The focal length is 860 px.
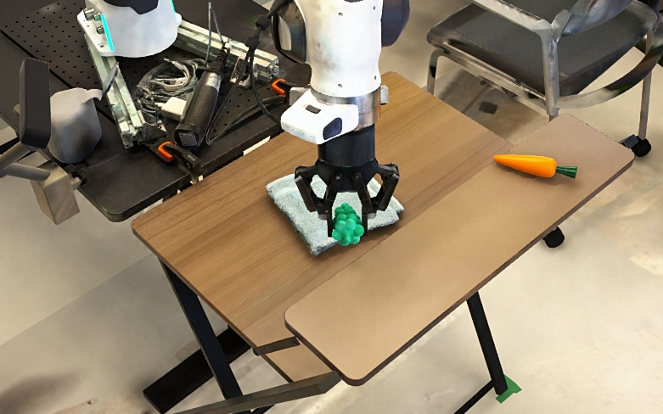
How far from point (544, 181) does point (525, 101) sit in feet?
5.032

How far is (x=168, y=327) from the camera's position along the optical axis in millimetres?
2155

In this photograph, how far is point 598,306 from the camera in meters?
2.192

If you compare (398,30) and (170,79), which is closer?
(398,30)

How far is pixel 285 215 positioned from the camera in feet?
4.706

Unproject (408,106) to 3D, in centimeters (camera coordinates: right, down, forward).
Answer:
(14.9, -19.4, 165.2)

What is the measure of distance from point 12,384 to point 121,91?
854 mm

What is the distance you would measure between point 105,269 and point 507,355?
106.9cm

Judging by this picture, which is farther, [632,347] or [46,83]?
[632,347]

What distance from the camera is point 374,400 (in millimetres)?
2000

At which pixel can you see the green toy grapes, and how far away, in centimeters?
(345,232), 116.2 centimeters

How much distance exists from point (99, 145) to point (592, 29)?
134.4 cm

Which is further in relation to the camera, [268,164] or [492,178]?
[268,164]

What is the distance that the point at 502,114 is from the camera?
9.006ft

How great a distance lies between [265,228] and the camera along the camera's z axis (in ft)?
4.687

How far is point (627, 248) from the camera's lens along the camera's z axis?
2.334 metres

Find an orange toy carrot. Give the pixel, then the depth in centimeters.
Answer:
(534, 163), 130.8 centimeters

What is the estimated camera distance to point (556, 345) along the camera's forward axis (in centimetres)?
210.7

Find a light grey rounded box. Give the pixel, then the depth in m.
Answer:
(77, 138), 1.499 m

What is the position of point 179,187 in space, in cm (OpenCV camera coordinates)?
(-26.8, -3.5, 151.5)

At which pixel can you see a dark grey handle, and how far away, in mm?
[191,120], 1532 mm
